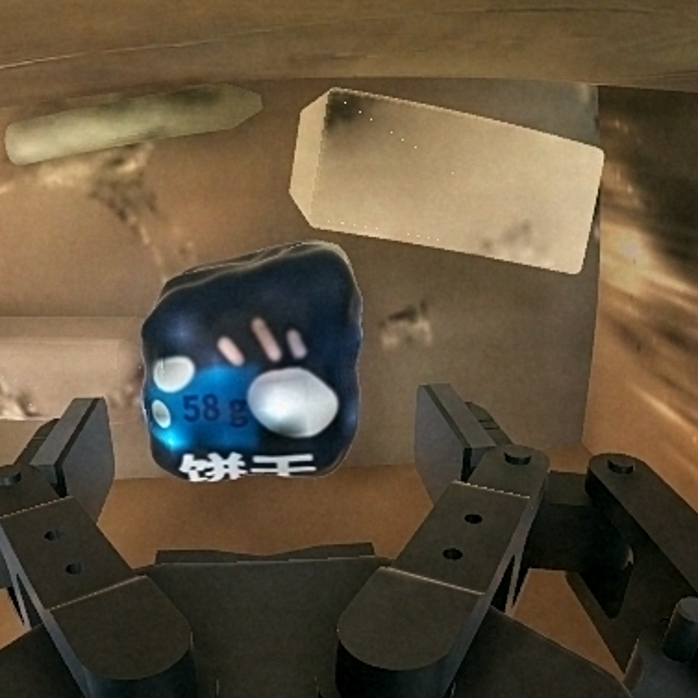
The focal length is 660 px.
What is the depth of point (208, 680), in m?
0.065
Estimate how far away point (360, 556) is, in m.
0.088
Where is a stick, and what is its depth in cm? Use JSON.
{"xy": [28, 134], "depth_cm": 16.5}
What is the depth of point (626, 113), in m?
0.159
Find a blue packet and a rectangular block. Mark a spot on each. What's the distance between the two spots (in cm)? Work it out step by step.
Blue packet: pixel (286, 410), depth ≈ 16.1 cm
Rectangular block: pixel (502, 180), depth ≈ 11.2 cm
Offset in the image plane ≈ 5.9 cm
Depth offset = 16.1 − 11.2 = 4.9 cm
Total distance = √(offset in the image plane² + depth offset²) = √(5.9² + 4.9²) = 7.7 cm
